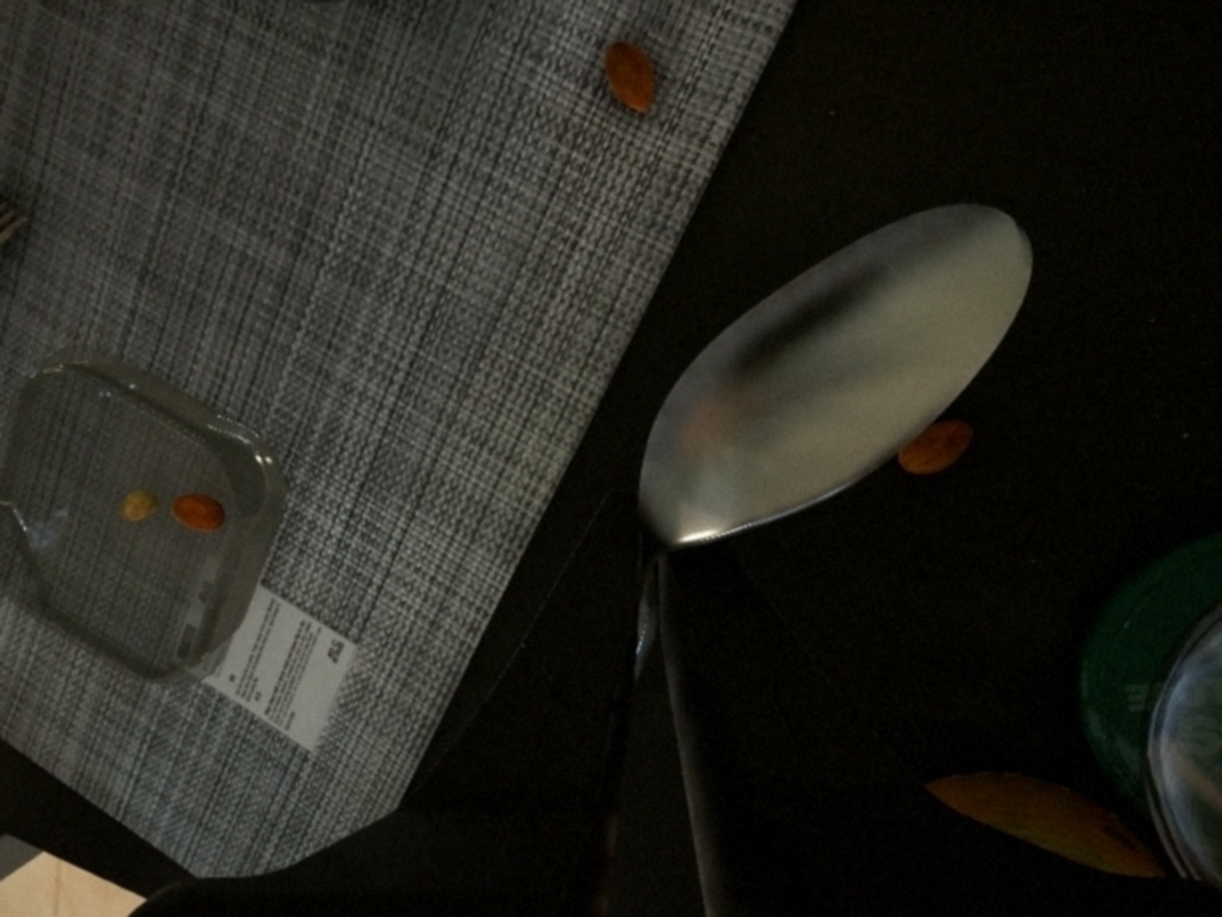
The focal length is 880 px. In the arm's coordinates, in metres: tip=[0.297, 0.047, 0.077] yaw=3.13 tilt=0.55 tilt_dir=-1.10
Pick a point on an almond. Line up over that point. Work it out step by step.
Almond: at (952, 441)
Going straight down, the gripper lands at: (748, 408)
Offset right in the picture ~ 0.051 m
Offset up in the picture ~ -0.005 m
Picture right, in the arm's axes = (cos(yaw), sin(yaw)) = (cos(3.13), sin(3.13)) = (-1.000, 0.012)
Picture up, in the arm's axes = (-sin(yaw), cos(yaw)) = (-0.012, -1.000)
Move = offset right * picture right + offset up * picture up = 0.051 * (-1.000, 0.012) + (-0.005) * (-0.012, -1.000) = (-0.051, 0.006) m
New position = tip + move = (0.297, 0.047) + (-0.051, 0.006) = (0.246, 0.053) m
Distance to move = sqrt((-0.051)**2 + 0.006**2) = 0.051 m
Lined up to begin with (within 0.02 m)? 0.051 >= 0.02, so no
